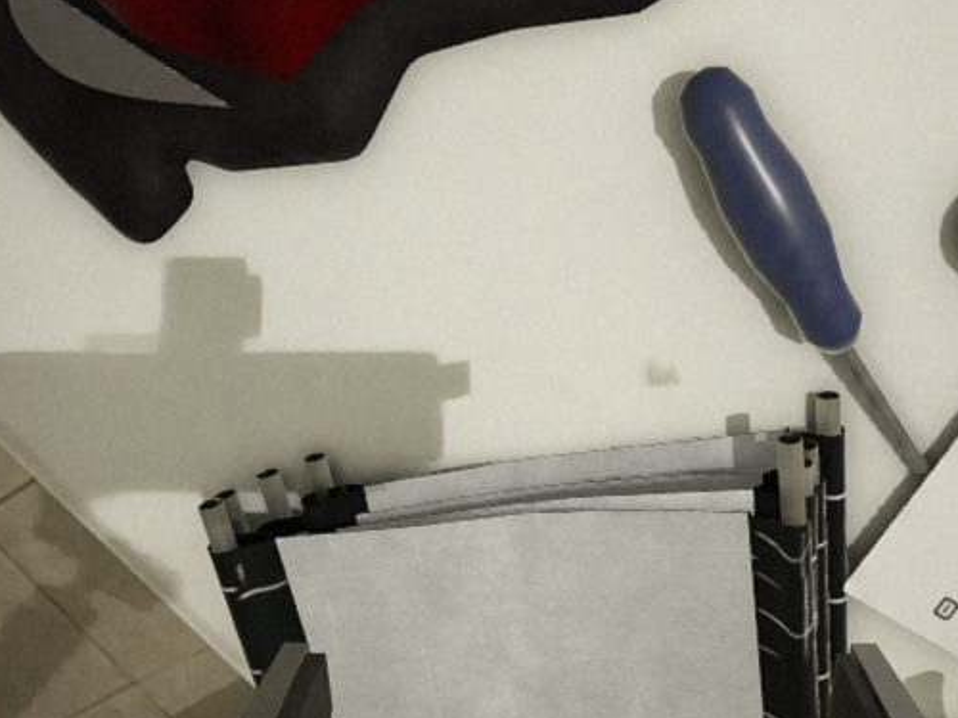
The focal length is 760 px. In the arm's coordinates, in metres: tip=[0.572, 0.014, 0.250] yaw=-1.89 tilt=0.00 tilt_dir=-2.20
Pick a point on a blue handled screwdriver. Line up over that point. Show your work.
Blue handled screwdriver: at (740, 182)
Where the gripper would land: (566, 318)
Error right in the picture ≈ 0.061 m
Error up in the picture ≈ 0.060 m
Picture right, in the arm's axes = (cos(yaw), sin(yaw)) = (cos(-1.89), sin(-1.89)) = (-0.314, -0.949)
Picture up, in the arm's axes = (-sin(yaw), cos(yaw)) = (0.949, -0.314)
Move = error right × picture right + error up × picture up = 0.061 × (-0.314, -0.949) + 0.060 × (0.949, -0.314) = (0.038, -0.077) m
New position = tip + move = (0.572, 0.014) + (0.038, -0.077) = (0.610, -0.063) m
Distance to move = √(0.038² + (-0.077)²) = 0.086 m
Already lined up (within 0.02 m)? 0.086 ≥ 0.02, so no
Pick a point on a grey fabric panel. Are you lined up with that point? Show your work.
Grey fabric panel: at (525, 634)
Where the gripper would land: (566, 318)
Error right in the picture ≈ -0.018 m
Error up in the picture ≈ -0.144 m
Picture right, in the arm's axes = (cos(yaw), sin(yaw)) = (cos(-1.89), sin(-1.89)) = (-0.314, -0.949)
Picture up, in the arm's axes = (-sin(yaw), cos(yaw)) = (0.949, -0.314)
Move = error right × picture right + error up × picture up = -0.018 × (-0.314, -0.949) + (-0.144) × (0.949, -0.314) = (-0.131, 0.062) m
New position = tip + move = (0.572, 0.014) + (-0.131, 0.062) = (0.441, 0.076) m
Distance to move = √((-0.131)² + 0.062²) = 0.145 m
Lined up (within 0.02 m)? 0.145 ≥ 0.02, so no
